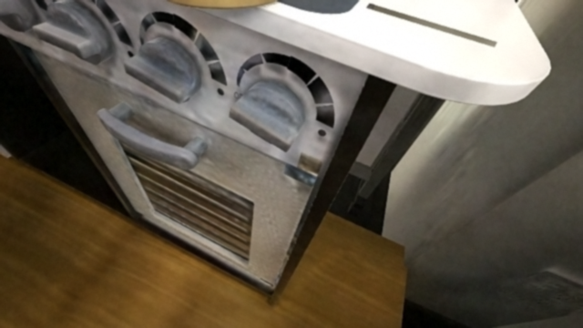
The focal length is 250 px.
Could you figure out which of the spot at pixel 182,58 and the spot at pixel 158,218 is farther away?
spot at pixel 158,218

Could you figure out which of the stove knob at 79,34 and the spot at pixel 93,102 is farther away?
spot at pixel 93,102

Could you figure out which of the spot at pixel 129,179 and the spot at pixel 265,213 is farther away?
spot at pixel 129,179

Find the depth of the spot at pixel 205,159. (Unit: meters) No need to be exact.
0.23

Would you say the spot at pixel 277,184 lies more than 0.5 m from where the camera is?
No

